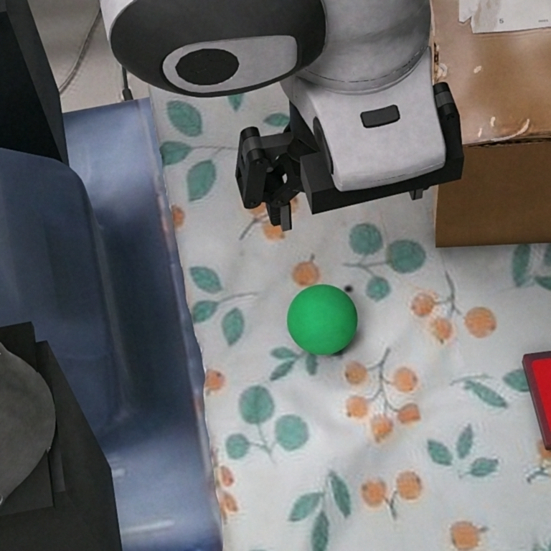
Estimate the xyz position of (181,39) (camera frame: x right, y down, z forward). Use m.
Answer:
(-0.047, -0.117, 0.728)

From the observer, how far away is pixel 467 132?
3.794 feet

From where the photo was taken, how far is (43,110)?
1.618 meters

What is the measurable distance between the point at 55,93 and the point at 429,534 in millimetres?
830

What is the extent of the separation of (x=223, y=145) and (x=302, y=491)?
0.342 metres

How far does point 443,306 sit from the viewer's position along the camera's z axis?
4.214 feet

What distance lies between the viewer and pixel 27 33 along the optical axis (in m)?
1.604

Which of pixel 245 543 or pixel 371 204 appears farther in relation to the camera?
pixel 371 204

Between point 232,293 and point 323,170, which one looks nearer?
point 323,170

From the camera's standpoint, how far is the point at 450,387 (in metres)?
1.252

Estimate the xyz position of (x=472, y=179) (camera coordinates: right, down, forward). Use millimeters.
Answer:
(162, -79, 1207)

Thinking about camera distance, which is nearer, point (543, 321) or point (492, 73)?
point (492, 73)

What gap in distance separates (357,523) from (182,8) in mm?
598

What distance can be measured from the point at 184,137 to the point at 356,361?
0.276 meters

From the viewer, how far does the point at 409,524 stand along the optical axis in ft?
3.945

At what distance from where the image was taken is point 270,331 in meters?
1.284

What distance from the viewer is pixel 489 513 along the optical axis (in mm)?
1203

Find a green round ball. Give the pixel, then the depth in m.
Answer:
[316, 319], 1.224 m
